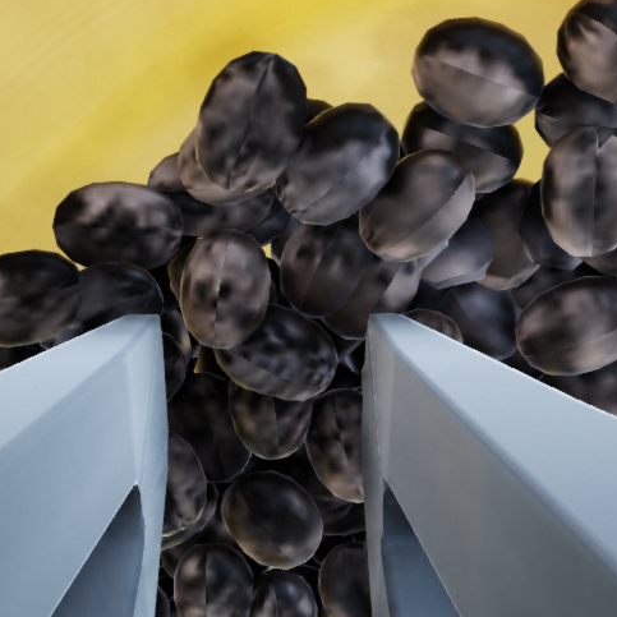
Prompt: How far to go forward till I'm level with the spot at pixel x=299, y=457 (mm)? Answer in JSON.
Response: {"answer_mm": 7}

